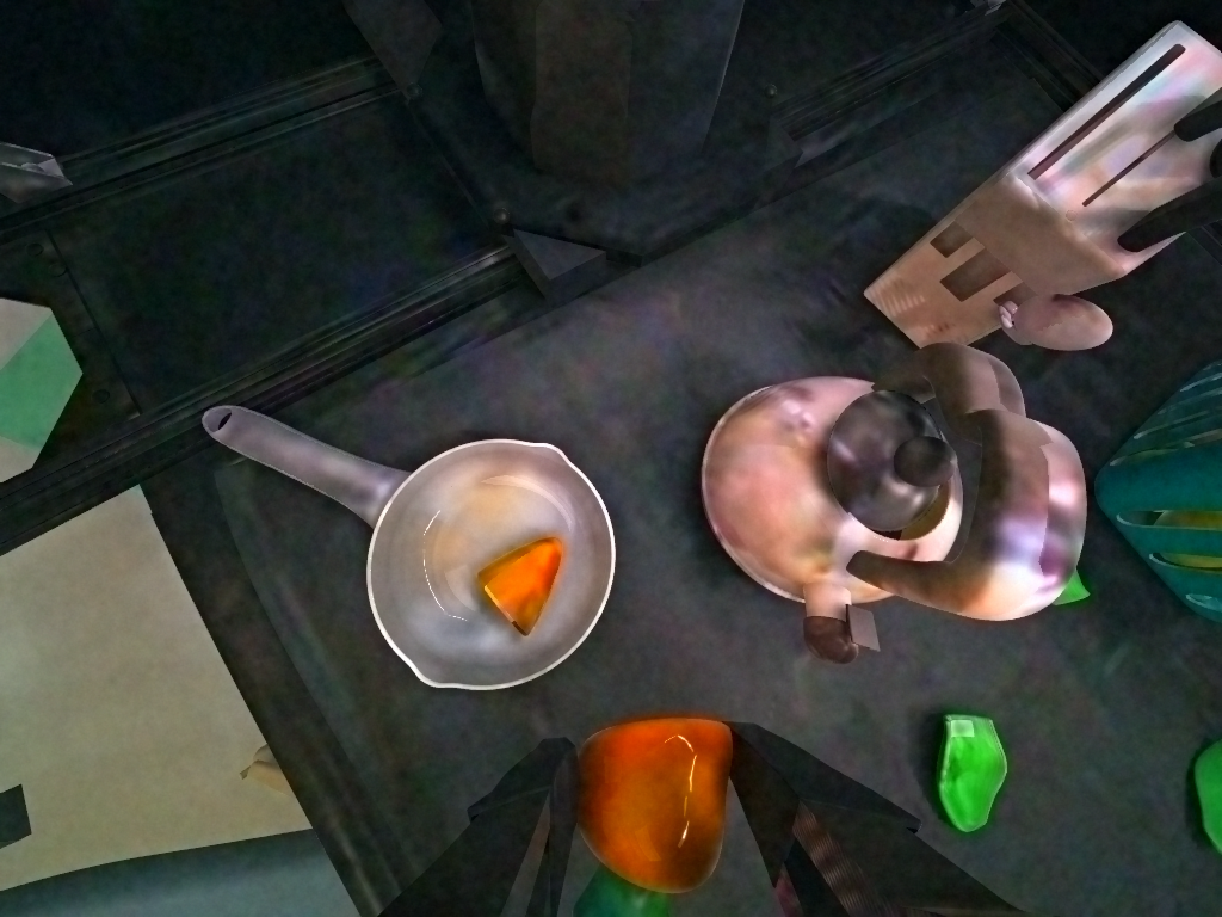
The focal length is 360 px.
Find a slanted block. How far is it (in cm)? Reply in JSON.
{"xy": [1006, 248], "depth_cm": 18.2}
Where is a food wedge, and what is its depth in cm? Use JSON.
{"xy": [504, 582], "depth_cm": 16.2}
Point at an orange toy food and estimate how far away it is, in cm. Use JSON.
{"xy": [661, 806], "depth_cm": 7.8}
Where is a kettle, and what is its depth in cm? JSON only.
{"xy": [777, 492], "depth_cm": 15.8}
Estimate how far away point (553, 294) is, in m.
0.20
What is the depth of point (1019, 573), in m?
0.09
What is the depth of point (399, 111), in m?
0.26
